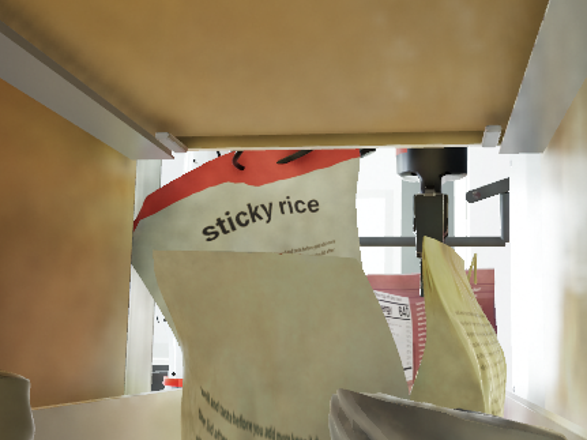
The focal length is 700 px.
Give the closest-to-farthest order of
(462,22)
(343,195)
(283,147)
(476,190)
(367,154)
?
(462,22), (283,147), (343,195), (367,154), (476,190)

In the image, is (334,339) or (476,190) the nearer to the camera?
(334,339)

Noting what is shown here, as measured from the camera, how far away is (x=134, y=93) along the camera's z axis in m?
0.51

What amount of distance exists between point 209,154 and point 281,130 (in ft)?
2.07

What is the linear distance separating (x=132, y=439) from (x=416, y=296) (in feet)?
1.03

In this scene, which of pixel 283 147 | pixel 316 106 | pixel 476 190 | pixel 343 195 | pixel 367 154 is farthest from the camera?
pixel 476 190

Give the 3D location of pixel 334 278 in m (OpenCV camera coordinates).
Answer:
(0.023, 0.033, 0.385)

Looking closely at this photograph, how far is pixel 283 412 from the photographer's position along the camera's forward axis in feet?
1.27

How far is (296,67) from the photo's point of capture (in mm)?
448

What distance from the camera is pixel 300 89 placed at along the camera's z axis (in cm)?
48.5

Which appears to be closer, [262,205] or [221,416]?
[221,416]

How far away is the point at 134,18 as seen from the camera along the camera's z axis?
15.47 inches

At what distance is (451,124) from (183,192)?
26.5 centimetres

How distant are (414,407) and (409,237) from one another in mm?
1373

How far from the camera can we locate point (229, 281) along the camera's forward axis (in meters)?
0.41

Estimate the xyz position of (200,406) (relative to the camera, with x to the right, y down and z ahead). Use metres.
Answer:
(-0.054, 0.109, 0.408)

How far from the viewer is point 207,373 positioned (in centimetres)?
41.1

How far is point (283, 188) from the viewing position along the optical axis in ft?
2.13

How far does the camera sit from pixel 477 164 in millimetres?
2533

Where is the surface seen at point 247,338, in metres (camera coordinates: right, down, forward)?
(-0.027, 0.069, 0.405)

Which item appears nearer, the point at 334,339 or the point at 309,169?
the point at 334,339

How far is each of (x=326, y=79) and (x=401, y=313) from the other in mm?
327
